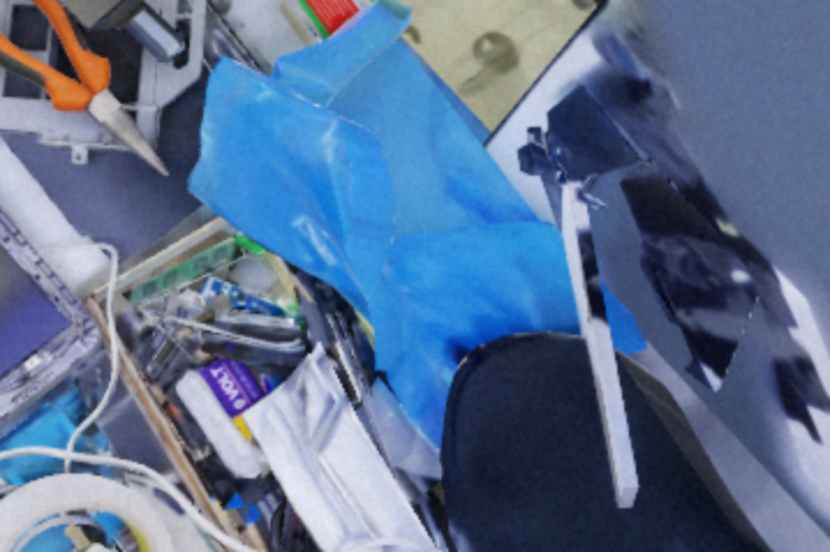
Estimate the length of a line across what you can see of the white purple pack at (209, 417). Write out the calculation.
Actual size ≈ 7.1 cm
Edge pixels: (180, 381), (256, 475)
Apparent size = √((256 - 180)² + (475 - 381)²) = 121 px
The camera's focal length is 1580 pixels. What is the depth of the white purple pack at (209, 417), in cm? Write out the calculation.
Depth = focal length · actual size / apparent size = 1580 · 7.1 / 121 = 92.7 cm
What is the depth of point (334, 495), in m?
0.859
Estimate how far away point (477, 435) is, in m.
0.868
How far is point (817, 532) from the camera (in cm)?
97.6
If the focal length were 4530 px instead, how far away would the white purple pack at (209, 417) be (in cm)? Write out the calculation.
Depth = focal length · actual size / apparent size = 4530 · 7.1 / 121 = 265.8 cm
